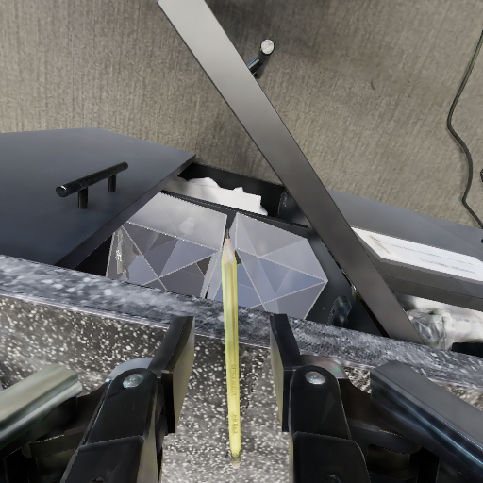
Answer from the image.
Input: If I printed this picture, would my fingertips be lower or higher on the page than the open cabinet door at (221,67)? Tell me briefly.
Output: The fingertips are lower in the picture.
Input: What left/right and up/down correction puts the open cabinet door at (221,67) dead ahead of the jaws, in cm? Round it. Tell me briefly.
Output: 1 cm to the left and 12 cm up.
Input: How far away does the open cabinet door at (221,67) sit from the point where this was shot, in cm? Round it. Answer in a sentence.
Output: I'd say 14 cm.
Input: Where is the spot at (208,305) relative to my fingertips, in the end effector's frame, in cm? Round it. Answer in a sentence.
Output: It's 2 cm to the left, 2 cm down and 7 cm forward.
